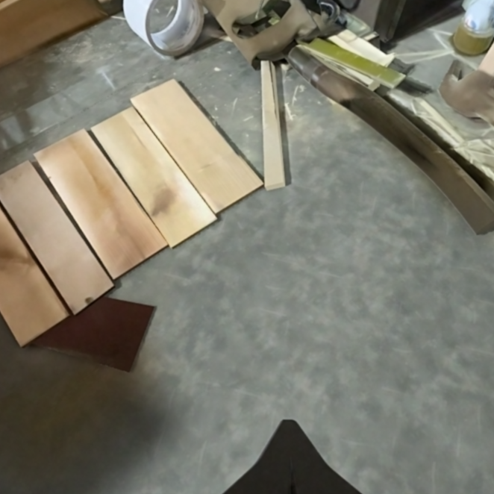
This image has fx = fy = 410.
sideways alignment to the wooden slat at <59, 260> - Left: 10 in
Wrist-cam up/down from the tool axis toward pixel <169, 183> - Up
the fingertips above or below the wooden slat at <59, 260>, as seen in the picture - Below
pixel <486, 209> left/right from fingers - Right: 9 in
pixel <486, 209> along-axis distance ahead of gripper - 13 in
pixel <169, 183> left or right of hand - Left
